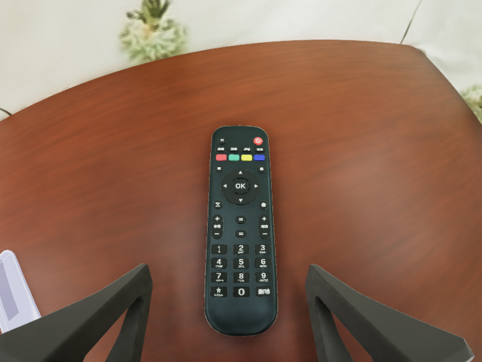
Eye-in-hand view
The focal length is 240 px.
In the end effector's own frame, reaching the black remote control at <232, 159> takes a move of 0.3 centimetres to the right, 2.9 centimetres up and 8.1 centimetres forward.
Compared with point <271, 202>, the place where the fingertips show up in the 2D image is lower.
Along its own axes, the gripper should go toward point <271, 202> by 2.7 centimetres to the right and 0.8 centimetres up.
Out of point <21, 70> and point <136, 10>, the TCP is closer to point <136, 10>.
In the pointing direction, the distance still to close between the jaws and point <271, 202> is 5.8 centimetres.
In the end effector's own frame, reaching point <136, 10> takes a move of 9.0 centimetres to the left, 16.3 centimetres up and 15.3 centimetres forward.
